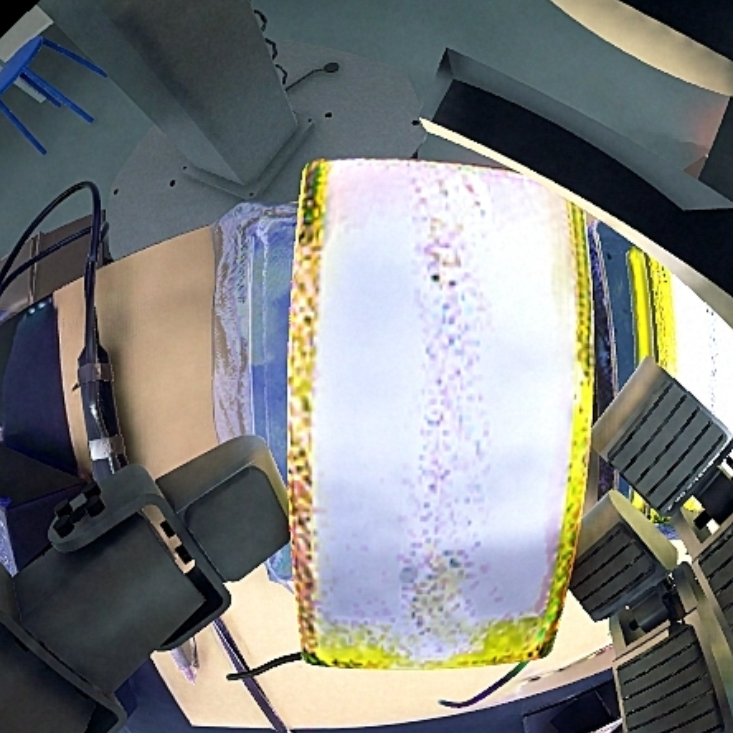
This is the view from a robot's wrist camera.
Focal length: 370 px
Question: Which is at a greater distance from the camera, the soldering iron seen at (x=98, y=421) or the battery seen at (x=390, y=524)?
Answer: The soldering iron.

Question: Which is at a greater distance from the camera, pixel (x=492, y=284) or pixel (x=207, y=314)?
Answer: Pixel (x=207, y=314).

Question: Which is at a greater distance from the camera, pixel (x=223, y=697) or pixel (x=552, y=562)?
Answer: Pixel (x=223, y=697).

